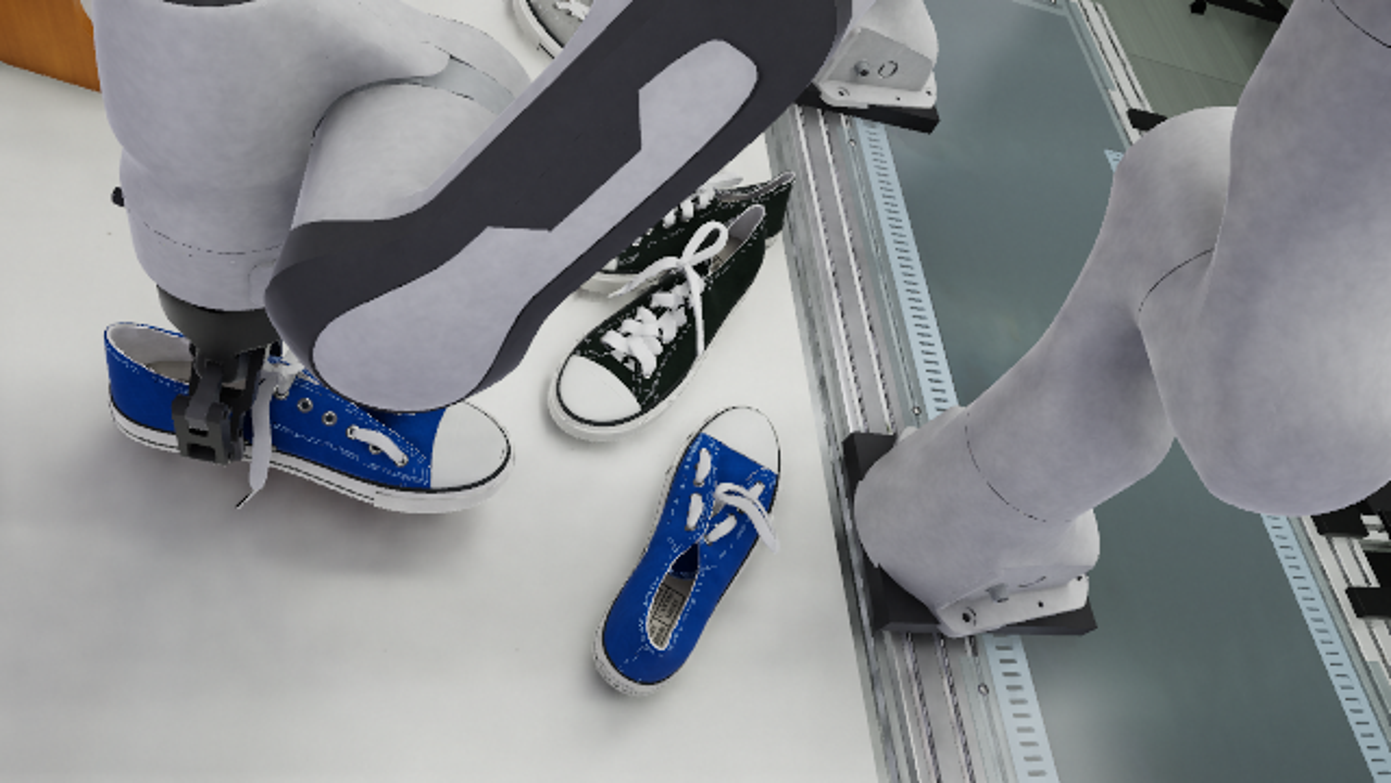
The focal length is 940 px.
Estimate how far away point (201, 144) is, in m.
0.368
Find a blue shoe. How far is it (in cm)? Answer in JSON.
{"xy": [700, 520], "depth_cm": 66.8}
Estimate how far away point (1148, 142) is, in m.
0.565
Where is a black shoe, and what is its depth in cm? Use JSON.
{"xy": [618, 379], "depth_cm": 74.1}
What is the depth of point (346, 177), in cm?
35.6
